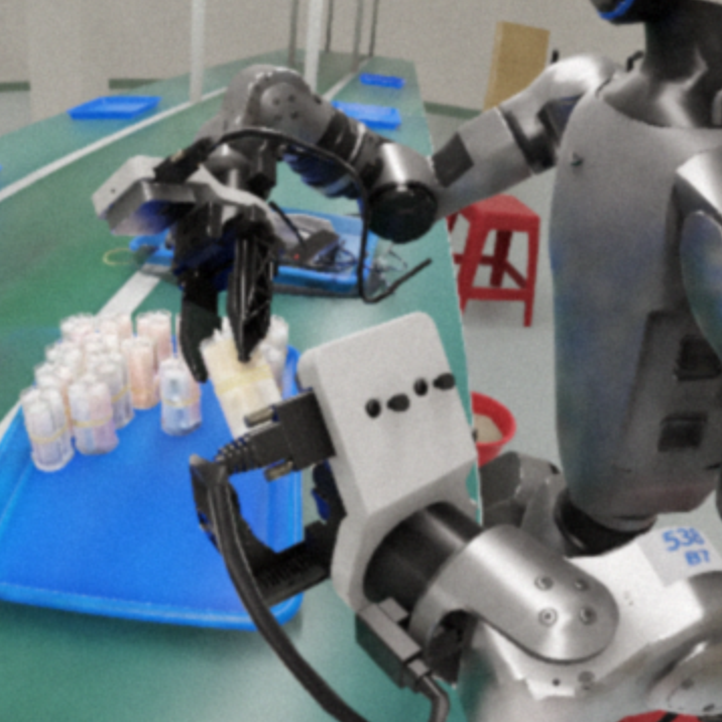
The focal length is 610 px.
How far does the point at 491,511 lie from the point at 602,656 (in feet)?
1.555

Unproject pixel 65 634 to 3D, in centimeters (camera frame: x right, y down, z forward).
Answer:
(-18.8, 18.0, 33.3)

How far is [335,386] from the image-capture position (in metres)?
0.185

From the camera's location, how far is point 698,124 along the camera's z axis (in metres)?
0.258

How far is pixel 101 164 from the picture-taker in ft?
4.109

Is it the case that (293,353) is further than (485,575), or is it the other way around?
(293,353)

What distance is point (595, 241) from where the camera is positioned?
31.4 centimetres

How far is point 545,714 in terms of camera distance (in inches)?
5.74

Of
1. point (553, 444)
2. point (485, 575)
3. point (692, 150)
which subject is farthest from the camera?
point (553, 444)

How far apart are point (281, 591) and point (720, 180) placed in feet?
0.823

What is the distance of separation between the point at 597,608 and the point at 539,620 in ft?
0.061

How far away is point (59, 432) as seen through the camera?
0.440 metres

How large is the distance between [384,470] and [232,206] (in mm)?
233

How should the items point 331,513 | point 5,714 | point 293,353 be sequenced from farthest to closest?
1. point 293,353
2. point 5,714
3. point 331,513

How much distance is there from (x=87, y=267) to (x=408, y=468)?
2.410 feet

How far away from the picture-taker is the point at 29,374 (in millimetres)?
562

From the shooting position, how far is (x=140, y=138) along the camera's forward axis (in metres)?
1.502

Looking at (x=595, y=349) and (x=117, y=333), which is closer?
(x=595, y=349)

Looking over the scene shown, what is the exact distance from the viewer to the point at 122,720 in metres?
0.293

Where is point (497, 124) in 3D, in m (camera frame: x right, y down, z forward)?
(0.112, -0.188, 0.453)

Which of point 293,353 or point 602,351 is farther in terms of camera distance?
point 293,353

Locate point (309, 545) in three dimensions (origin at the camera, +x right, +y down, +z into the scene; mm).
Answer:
(-19, 72, 229)

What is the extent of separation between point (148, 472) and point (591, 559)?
0.378 m
